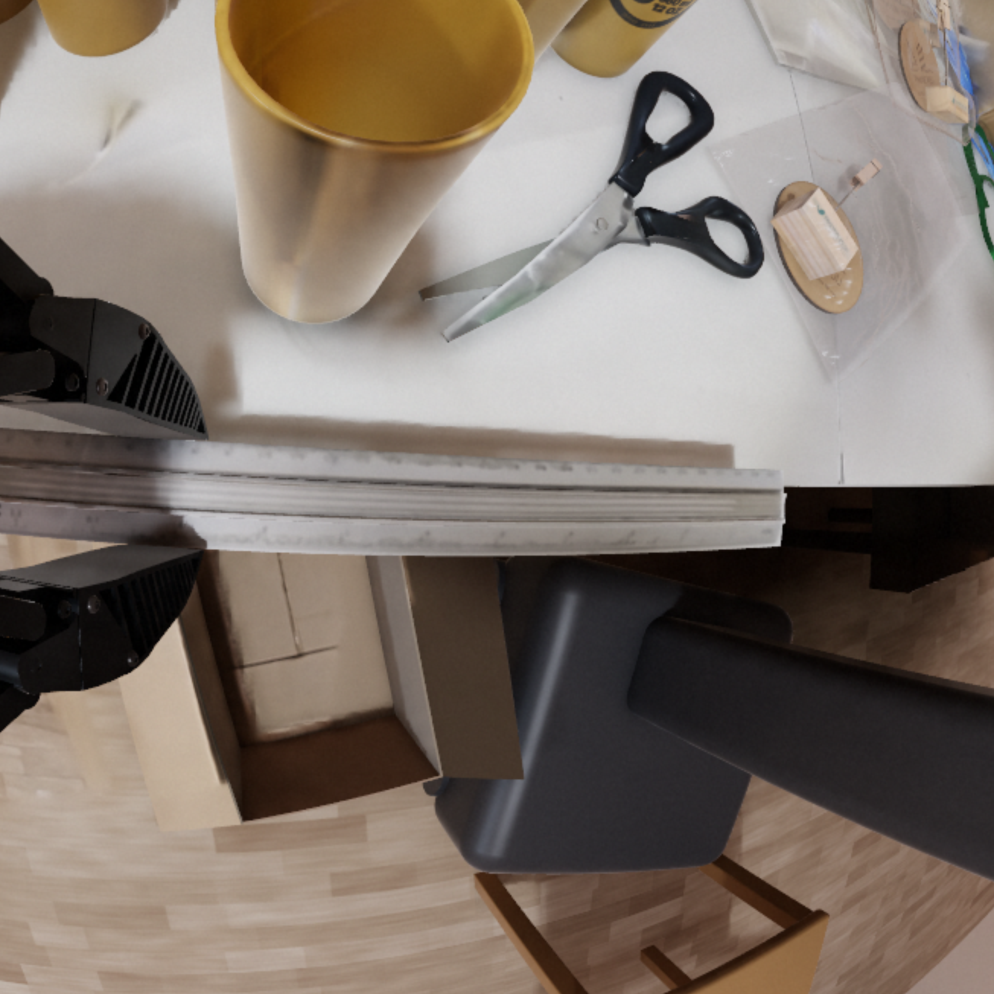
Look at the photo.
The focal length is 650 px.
Figure out the three-component gripper-frame offset to the clear bag near column 862, row 226. (Unit: cm)
Answer: 30.3 cm to the right, 14.0 cm up and 13.1 cm forward to get there.
